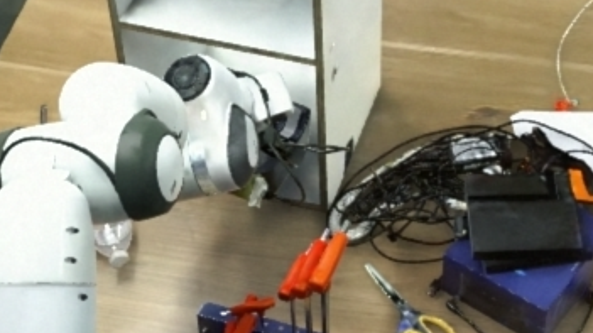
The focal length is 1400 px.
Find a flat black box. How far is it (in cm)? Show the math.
Pixel: (517, 213)
Endpoints: (468, 217), (576, 214)
Span in the image = √((576 − 468)² + (217 − 214)²) = 108 px
Physical span ≈ 15.4 cm
Distance from the camera = focal length × physical span / span in the image = 1400 × 15.4 / 108 = 199.6 cm
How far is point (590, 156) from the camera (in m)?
2.233
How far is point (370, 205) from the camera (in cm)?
211.3
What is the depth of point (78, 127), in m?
1.434
